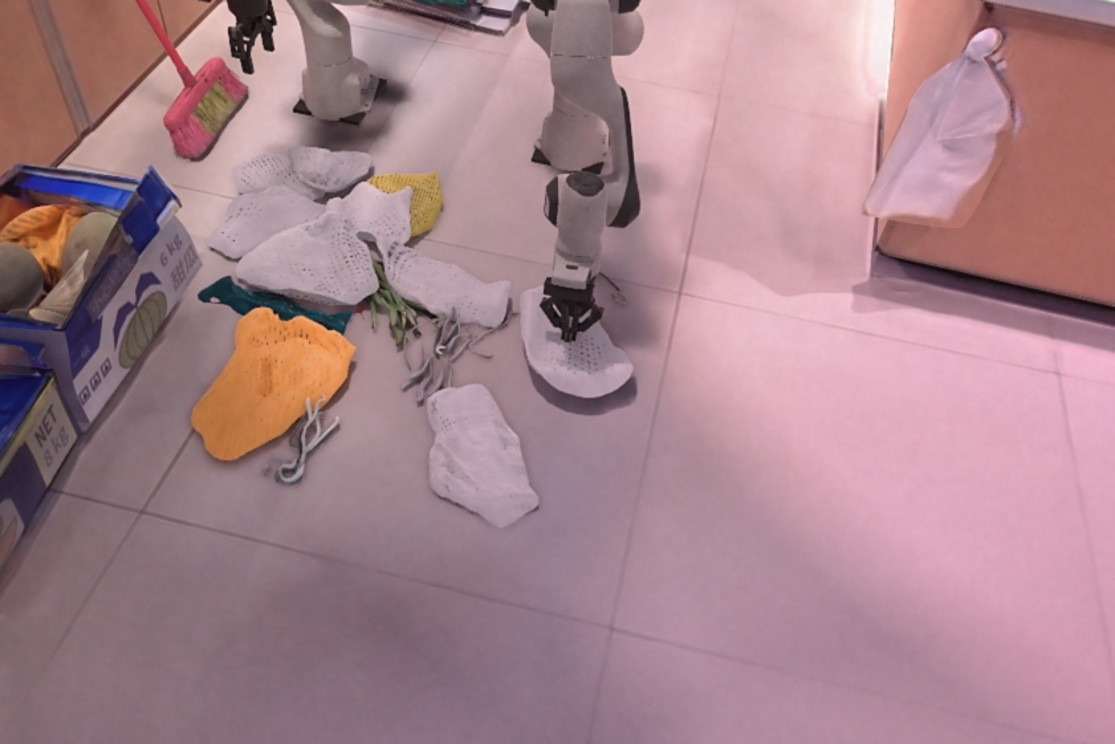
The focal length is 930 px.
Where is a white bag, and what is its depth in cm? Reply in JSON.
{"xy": [951, 118], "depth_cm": 172.8}
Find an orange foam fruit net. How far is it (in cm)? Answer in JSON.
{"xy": [239, 423], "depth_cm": 163.2}
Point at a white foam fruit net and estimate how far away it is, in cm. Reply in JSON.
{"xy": [599, 382], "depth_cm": 175.0}
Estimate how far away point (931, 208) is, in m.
1.835
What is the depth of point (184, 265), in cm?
187.0
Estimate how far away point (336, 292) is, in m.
1.867
